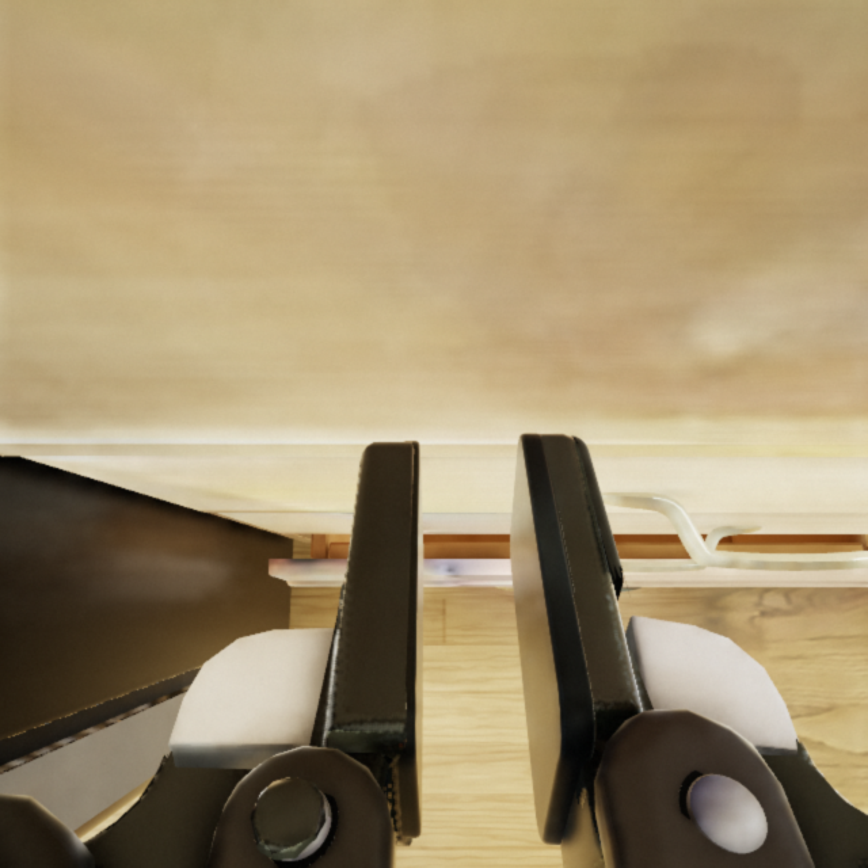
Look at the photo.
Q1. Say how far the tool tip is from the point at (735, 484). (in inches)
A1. About 5.8 inches

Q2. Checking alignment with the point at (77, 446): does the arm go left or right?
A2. Left

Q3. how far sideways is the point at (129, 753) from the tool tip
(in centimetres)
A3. Left by 18.1 centimetres

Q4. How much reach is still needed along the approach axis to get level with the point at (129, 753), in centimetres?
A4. About 12.7 centimetres

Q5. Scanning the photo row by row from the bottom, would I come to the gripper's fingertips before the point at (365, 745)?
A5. No

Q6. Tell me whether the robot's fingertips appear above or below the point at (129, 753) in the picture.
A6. Above

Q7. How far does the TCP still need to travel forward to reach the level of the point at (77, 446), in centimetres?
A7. About 5.2 centimetres

